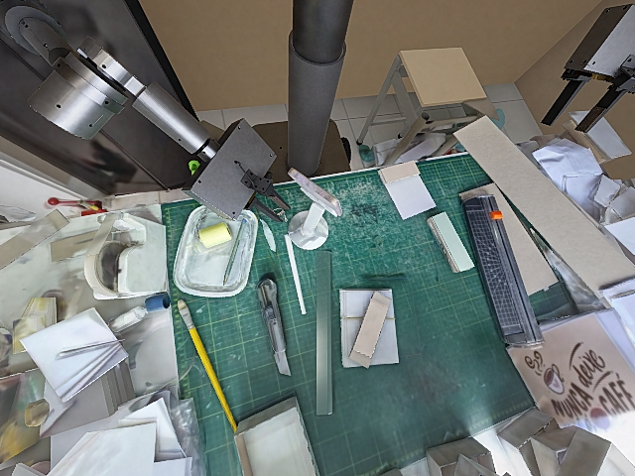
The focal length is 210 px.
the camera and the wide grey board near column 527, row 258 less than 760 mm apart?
Yes

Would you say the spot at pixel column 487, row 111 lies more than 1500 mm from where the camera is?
No

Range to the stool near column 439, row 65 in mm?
991 mm

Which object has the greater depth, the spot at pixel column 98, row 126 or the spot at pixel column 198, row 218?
The spot at pixel column 198, row 218

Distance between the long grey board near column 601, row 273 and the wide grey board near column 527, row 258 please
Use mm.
132 mm

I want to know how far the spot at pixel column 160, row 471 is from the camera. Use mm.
293 mm

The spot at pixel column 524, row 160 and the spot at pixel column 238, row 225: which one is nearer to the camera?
The spot at pixel column 238, row 225

